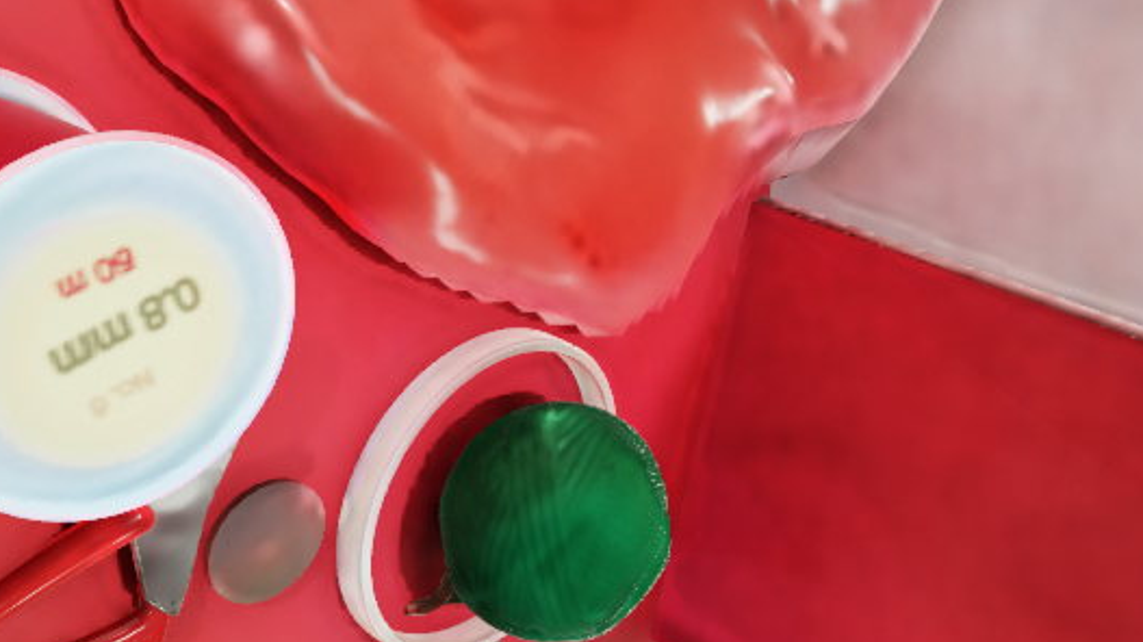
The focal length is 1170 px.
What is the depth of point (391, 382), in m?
0.253
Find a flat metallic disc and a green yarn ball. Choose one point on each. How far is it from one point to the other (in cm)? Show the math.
Flat metallic disc: at (267, 525), depth ≈ 23.6 cm
Green yarn ball: at (551, 536), depth ≈ 25.1 cm
Gap in the image plane ≈ 5.6 cm
Depth gap = 25.1 − 23.6 = 1.5 cm
Straight-line distance = √(gap in the image plane² + depth gap²) = √(5.6² + 1.5²) = 5.8 cm
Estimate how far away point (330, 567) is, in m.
0.258
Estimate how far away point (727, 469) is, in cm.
35.6
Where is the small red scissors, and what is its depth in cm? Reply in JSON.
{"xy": [172, 536], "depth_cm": 21.2}
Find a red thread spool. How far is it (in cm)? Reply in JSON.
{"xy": [96, 391], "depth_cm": 14.8}
